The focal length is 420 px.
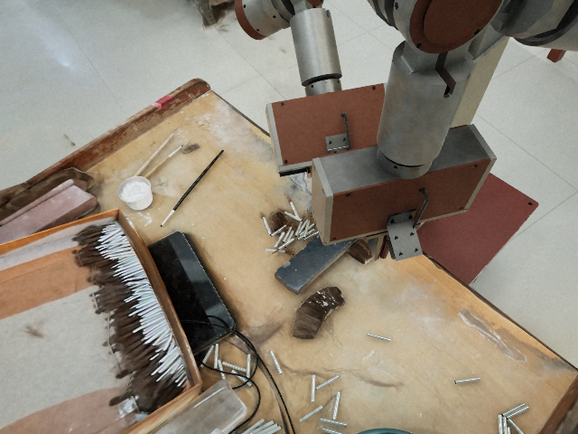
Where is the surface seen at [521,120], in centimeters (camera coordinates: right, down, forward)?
(102.6, -42.5, 186.1)

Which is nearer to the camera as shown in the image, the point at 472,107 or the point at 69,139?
the point at 472,107

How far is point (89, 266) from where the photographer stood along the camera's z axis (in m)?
0.578

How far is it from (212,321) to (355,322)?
18.8cm

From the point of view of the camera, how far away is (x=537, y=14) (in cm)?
29.0

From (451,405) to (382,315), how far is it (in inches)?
5.15

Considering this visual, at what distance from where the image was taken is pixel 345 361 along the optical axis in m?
0.532

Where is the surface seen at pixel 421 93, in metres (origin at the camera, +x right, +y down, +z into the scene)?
(0.086, -0.080, 0.273)

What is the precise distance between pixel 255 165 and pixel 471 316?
1.310 ft

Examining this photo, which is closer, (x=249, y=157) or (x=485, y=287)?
(x=249, y=157)

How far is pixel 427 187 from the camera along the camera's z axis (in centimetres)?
37.0

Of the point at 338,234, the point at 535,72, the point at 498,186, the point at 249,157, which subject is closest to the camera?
the point at 338,234

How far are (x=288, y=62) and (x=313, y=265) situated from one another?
5.756ft

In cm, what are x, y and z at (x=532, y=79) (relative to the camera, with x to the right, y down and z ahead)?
(115.8, -65.5, 200.5)

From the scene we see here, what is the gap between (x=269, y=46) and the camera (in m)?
2.200

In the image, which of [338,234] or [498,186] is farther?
[498,186]

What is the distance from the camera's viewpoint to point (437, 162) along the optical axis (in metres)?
0.359

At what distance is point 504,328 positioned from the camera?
548 millimetres

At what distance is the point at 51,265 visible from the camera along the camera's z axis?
0.581 m

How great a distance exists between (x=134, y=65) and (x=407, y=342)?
2.082 m

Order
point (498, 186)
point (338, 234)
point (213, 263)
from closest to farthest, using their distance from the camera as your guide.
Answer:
1. point (338, 234)
2. point (213, 263)
3. point (498, 186)

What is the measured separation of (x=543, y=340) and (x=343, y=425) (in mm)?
1142

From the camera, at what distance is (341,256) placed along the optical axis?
24.11 inches
